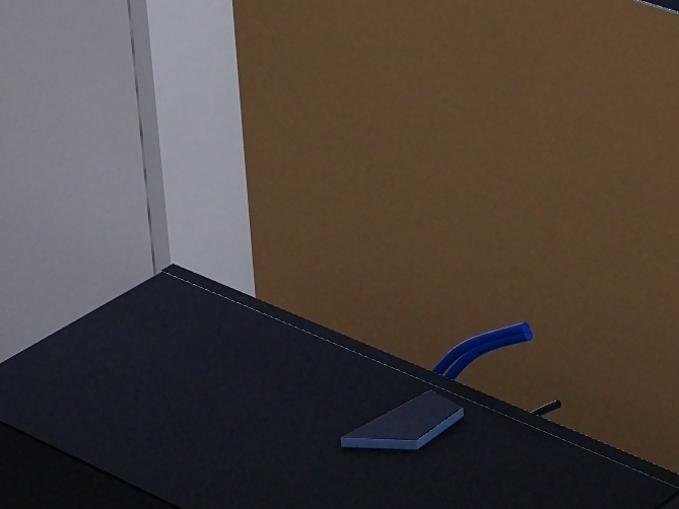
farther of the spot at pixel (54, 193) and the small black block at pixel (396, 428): spot at pixel (54, 193)
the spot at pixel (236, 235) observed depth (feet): 8.4
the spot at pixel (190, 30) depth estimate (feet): 8.0
